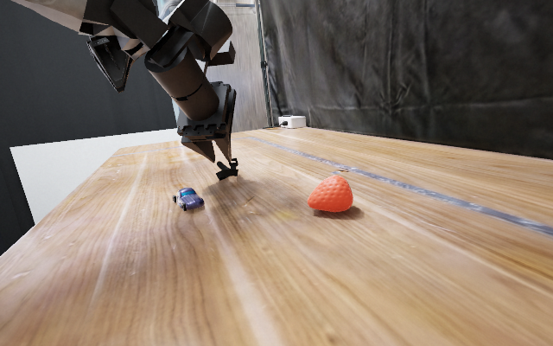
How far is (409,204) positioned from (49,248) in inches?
15.75

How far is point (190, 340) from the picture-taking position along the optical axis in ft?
0.552

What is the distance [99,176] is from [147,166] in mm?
101

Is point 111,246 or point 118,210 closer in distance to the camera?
point 111,246

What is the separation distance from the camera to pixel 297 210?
34.2 cm

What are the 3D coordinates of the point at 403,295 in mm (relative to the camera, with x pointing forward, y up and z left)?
(188, -81, -84)

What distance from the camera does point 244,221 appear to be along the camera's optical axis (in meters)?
0.325

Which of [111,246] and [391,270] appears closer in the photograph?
[391,270]

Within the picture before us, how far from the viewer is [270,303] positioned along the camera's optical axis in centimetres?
19.2

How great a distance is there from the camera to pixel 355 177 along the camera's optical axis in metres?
0.447

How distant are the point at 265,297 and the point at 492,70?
57.1 centimetres

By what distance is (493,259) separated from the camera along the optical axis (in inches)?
8.47

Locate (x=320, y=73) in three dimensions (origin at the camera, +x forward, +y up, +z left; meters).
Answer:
(1.002, 0.349, -0.154)

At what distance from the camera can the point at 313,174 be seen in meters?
0.489

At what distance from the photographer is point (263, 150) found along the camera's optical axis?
74.9 centimetres

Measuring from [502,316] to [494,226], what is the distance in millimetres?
127

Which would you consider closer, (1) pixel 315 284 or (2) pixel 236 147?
(1) pixel 315 284
